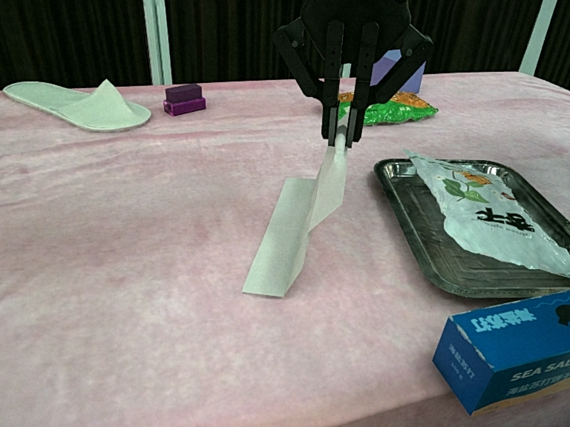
- Need depth of the white snack bag near (488, 222) from the camera. No need to be exact.
- 42cm
- Now determine: the white slipper near (58, 103) or the white napkin near (286, 265), which is farther from the camera?
- the white slipper
- Is the distance from the camera to the blue cracker box near (505, 370) smaller than the distance from the camera to the purple block near (177, 100)? (yes/no)
- yes
- Checking: how far is the spot at pixel (171, 344) from the purple block near (177, 100)? No need to be exact.
- 48cm
